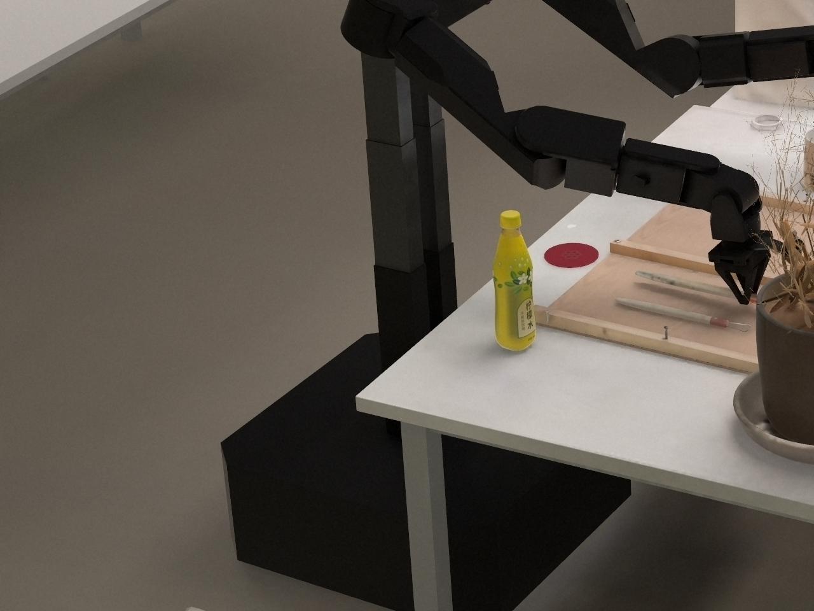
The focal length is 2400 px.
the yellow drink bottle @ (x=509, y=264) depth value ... 3.65 metres
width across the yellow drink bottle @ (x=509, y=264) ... 0.06 metres
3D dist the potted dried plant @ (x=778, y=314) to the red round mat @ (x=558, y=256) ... 0.69 metres
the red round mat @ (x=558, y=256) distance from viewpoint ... 4.00 metres
